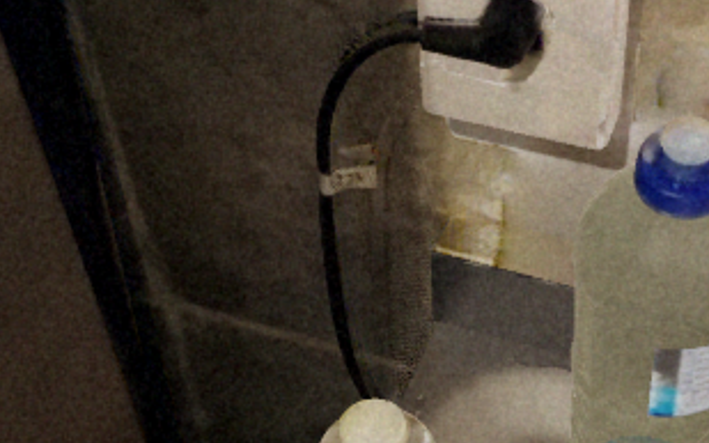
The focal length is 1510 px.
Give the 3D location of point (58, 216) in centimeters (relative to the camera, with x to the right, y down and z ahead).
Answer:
(-9.9, -0.1, 50.7)

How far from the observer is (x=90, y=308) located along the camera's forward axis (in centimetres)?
54.4

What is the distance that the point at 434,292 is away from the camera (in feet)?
2.085

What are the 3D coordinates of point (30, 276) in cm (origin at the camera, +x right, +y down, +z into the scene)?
(-10.6, 1.8, 49.8)

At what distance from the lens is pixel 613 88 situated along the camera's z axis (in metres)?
0.536

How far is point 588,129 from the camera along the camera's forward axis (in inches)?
21.55

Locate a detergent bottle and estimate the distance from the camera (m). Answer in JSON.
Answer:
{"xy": [664, 412], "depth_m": 0.473}

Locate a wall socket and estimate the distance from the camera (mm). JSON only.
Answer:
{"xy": [544, 5], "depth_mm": 513}

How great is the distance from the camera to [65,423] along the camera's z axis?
1.787 feet

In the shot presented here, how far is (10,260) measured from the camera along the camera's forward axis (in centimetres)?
48.3

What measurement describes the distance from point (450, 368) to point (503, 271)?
51 mm

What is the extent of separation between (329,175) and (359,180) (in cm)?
1.3

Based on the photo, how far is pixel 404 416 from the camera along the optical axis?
0.332 metres

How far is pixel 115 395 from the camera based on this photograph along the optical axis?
58.0 cm
